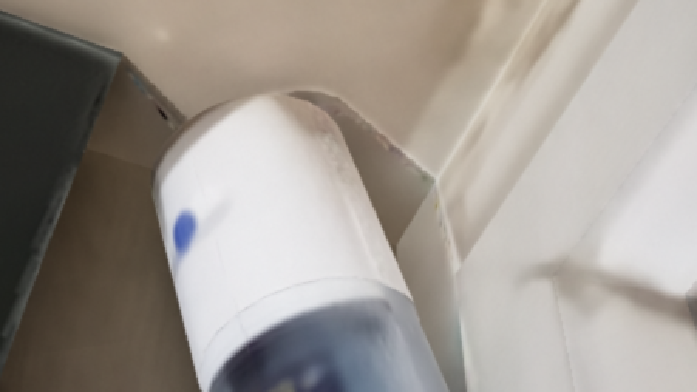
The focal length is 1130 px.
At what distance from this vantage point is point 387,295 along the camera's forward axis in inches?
9.50

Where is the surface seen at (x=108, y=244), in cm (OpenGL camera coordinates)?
(-6.2, -1.3, -29.0)

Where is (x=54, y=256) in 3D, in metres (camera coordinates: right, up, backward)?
(-0.073, -0.015, -0.279)

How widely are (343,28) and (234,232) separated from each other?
70 mm

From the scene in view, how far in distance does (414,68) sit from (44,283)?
0.109 m

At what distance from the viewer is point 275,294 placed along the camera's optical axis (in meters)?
0.235

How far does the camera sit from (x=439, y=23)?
0.946 feet

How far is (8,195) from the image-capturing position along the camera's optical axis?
23.3 cm

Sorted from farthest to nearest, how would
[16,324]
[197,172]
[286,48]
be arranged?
1. [286,48]
2. [197,172]
3. [16,324]

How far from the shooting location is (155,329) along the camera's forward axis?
10.82 inches

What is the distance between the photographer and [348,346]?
225 mm

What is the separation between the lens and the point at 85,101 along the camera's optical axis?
270 millimetres

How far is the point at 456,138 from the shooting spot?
311 mm

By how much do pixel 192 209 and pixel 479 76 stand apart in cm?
8.8

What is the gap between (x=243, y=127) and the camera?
0.268 m

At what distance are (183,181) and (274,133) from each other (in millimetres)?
24

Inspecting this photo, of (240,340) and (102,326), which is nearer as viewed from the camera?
(240,340)

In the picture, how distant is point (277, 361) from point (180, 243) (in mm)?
48

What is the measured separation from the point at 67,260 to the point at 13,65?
4.9cm

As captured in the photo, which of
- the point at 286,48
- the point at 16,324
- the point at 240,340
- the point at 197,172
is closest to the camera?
the point at 16,324

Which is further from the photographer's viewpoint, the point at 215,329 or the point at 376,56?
the point at 376,56

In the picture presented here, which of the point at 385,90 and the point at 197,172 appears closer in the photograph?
the point at 197,172

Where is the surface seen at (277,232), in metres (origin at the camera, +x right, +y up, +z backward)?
(-0.015, -0.008, -0.245)
